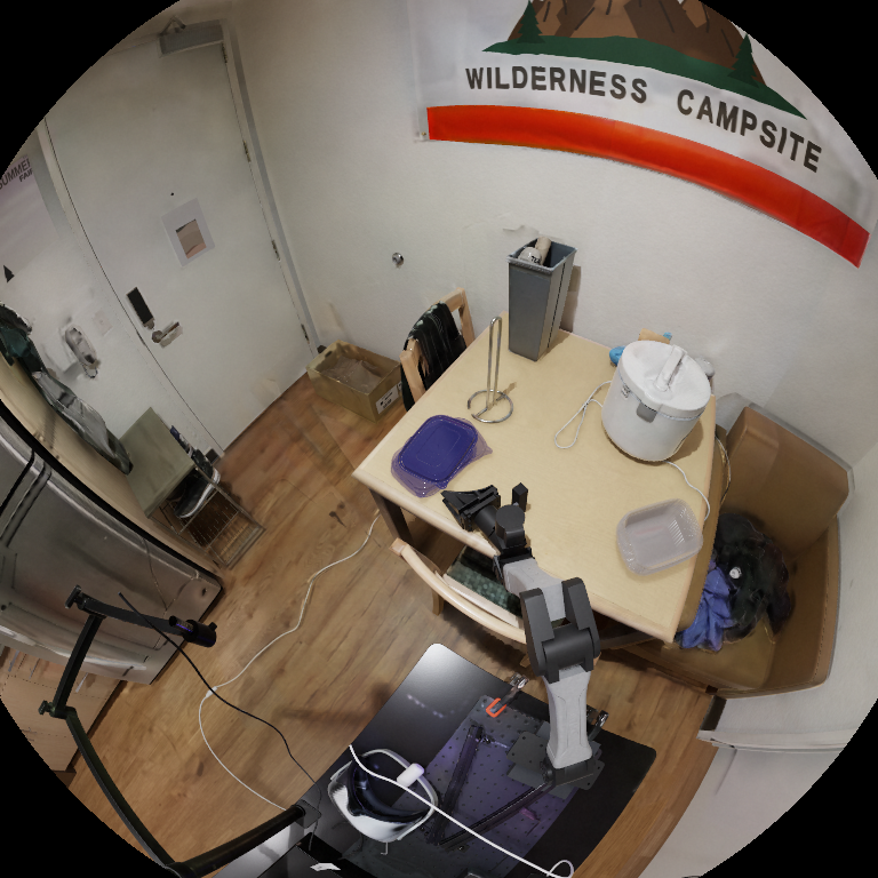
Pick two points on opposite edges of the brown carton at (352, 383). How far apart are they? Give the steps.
Real size ≈ 38.4 cm
Edges: (341, 406), (369, 351)
Size in the image = sqrt((369 - 341)^2 + (406 - 351)^2) = 62 px
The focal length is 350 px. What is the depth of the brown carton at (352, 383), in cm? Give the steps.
Distance = focal length * real size / size in the image = 350 * 38.4 / 62 = 216.8 cm
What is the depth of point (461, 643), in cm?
128.7
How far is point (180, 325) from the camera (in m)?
1.42
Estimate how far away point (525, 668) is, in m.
1.19
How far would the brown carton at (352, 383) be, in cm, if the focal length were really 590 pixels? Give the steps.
Distance = focal length * real size / size in the image = 590 * 38.4 / 62 = 365.4 cm
